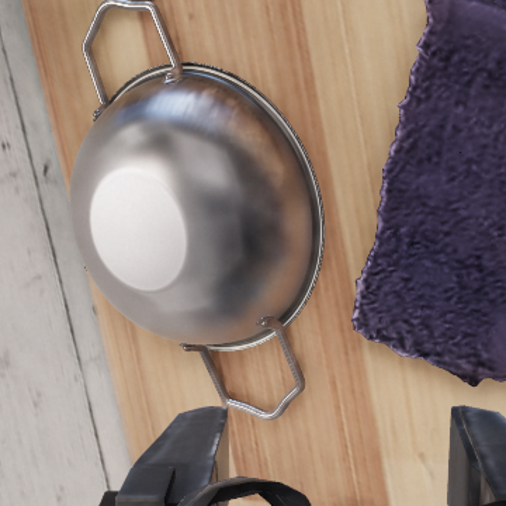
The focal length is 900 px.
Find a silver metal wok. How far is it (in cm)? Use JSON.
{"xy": [198, 229], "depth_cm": 26.3}
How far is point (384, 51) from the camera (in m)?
0.251
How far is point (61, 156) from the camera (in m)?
0.324
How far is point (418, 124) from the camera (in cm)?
24.1
